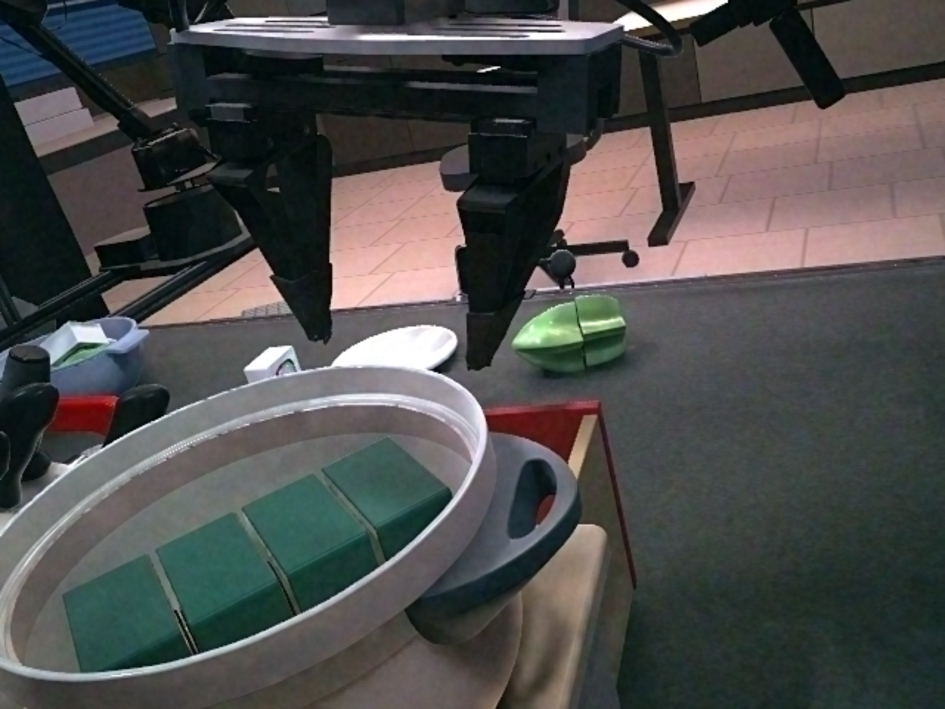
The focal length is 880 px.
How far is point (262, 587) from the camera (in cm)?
19.2
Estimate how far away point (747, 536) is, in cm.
39.8
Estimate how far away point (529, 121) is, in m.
0.261
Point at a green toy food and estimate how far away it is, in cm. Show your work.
Location: (597, 322)
Endpoints: (597, 295), (607, 361)
Size in pixels = √((607 − 597)² + (361 − 295)²) = 67 px
Actual size ≈ 4.4 cm
Distance from the camera = focal length × actual size ÷ size in pixels = 880 × 4.4 ÷ 67 = 57.8 cm
